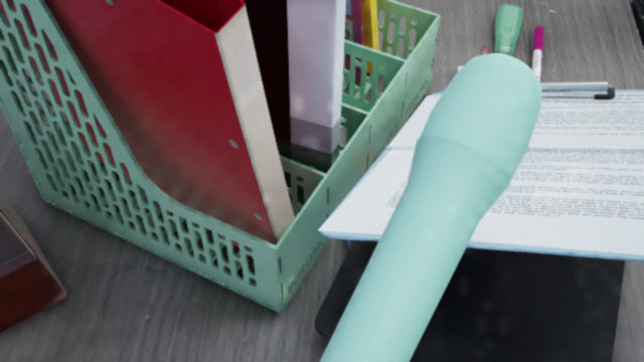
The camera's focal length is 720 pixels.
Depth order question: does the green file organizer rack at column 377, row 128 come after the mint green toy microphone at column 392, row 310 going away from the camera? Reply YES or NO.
YES
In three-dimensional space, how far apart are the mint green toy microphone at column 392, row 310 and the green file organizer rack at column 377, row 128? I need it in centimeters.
38.4 cm
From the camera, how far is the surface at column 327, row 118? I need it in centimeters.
54.0 cm
